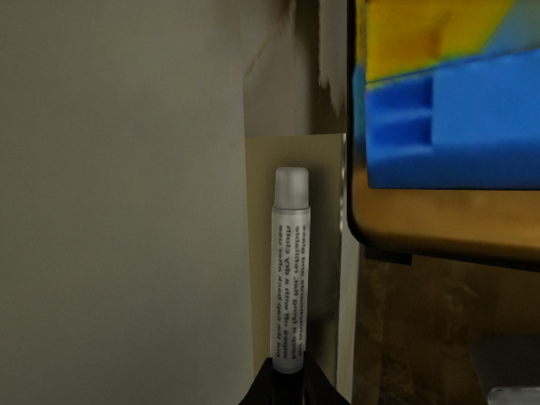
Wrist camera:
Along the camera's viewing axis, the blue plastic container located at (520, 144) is 5.3 inches out.
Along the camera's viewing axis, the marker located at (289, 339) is 4.6 inches out.
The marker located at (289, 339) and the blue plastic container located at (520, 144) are 6.5 inches apart.
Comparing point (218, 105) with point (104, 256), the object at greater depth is point (218, 105).
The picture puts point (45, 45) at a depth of 2.5 inches.
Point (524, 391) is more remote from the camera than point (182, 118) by 18.2 inches.
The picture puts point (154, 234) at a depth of 3.7 inches.
